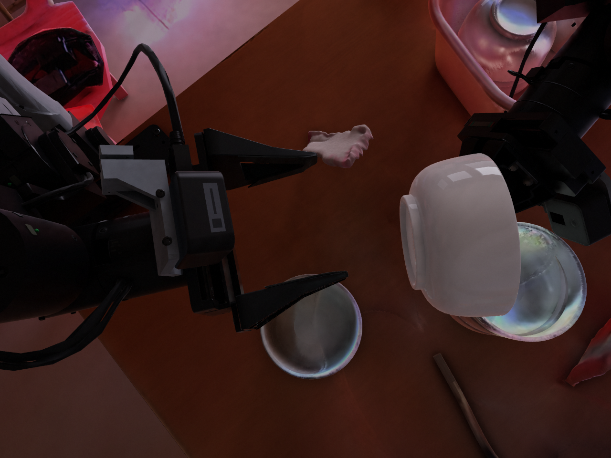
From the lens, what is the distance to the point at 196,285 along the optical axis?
0.781 ft

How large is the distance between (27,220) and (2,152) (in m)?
0.092

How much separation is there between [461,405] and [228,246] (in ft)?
1.281

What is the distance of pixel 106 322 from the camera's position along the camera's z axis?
9.07 inches

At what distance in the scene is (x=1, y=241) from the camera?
0.176 m

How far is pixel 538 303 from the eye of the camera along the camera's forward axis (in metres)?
0.408

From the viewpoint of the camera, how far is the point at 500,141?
0.293 meters

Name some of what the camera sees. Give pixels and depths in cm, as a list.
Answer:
- stacked white bowl (536, 293): 41.1 cm
- crumpled cloth (328, 145): 48.3 cm

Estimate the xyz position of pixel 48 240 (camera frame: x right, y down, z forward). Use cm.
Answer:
(-12.9, 0.6, 19.8)

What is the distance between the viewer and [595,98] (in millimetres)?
289

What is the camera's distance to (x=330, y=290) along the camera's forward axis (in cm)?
47.9

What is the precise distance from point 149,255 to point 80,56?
902 mm

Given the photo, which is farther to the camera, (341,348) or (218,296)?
(341,348)

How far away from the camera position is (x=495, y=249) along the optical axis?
0.734ft

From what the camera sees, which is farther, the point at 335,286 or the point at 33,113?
the point at 335,286

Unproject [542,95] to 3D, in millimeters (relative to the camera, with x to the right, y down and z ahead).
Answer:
(181, -102, 298)

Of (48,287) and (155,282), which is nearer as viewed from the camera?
(48,287)

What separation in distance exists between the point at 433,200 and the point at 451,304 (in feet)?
0.223
